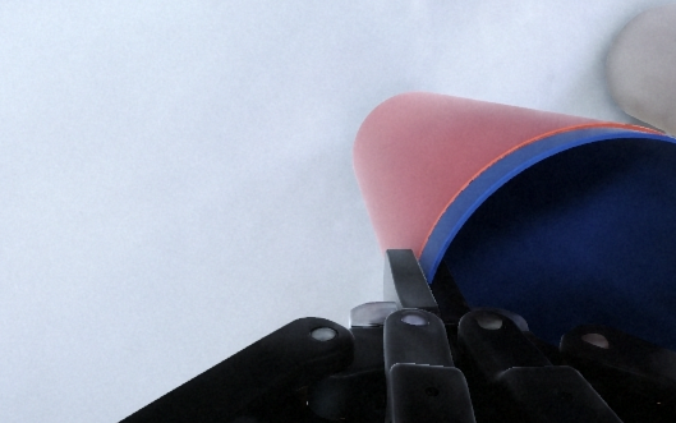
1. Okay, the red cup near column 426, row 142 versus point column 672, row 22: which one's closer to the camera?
red cup near column 426, row 142
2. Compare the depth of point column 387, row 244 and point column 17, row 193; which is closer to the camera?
point column 387, row 244
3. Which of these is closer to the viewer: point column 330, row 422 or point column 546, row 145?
point column 330, row 422
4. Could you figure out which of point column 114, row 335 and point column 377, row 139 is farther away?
point column 114, row 335
